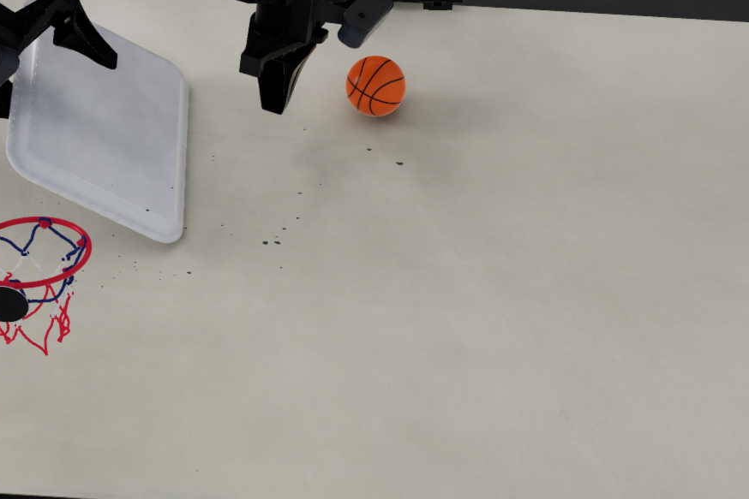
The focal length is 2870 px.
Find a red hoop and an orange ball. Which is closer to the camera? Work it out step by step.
Red hoop: at (12, 301), depth ≈ 230.9 cm
Orange ball: at (365, 89), depth ≈ 279.5 cm
Comparison: 230.9 < 279.5
Answer: red hoop
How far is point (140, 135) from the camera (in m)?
2.748
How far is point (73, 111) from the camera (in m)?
2.710
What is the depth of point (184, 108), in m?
2.833
